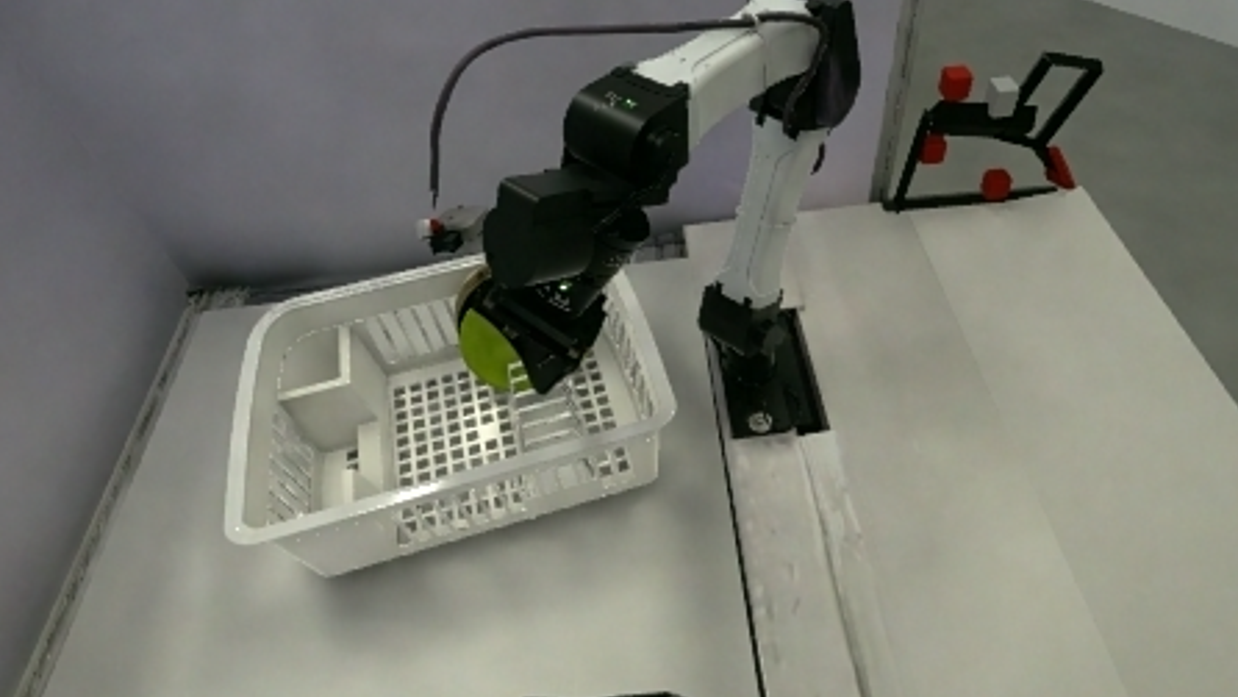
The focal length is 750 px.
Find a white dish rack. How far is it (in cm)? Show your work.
Location: (303, 351)
Edge pixels: (395, 275), (469, 535)
Size in pixels = √((469 - 395)² + (535 - 275)²) = 270 px
Actual size ≈ 31.9 cm
Distance = focal length × actual size / size in pixels = 750 × 31.9 / 270 = 88.6 cm
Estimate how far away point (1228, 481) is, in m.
0.823
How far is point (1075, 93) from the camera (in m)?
1.014
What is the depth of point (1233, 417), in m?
0.874
